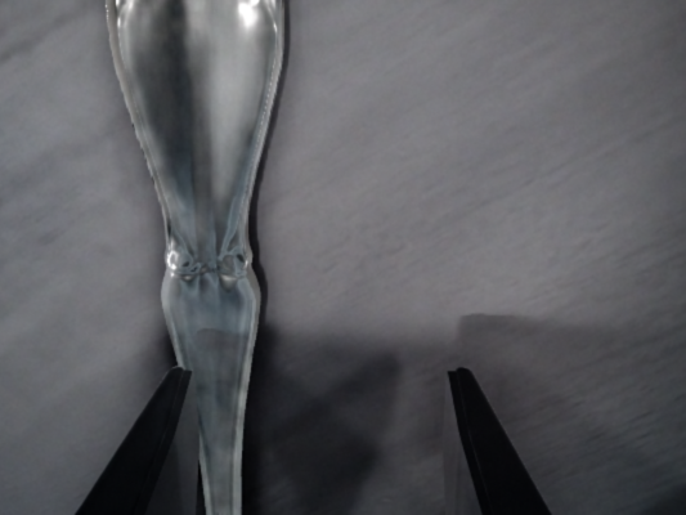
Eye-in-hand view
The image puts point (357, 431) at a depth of 13.7 cm.
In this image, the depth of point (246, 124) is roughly 10.7 cm.
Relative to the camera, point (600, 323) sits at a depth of 12.6 cm.
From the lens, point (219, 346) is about 12.3 cm away.
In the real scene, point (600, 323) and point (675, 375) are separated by 1.5 cm, point to point.
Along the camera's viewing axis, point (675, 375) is 13.1 cm out.
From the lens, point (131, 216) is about 11.8 cm away.
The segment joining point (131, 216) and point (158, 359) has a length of 2.3 cm.
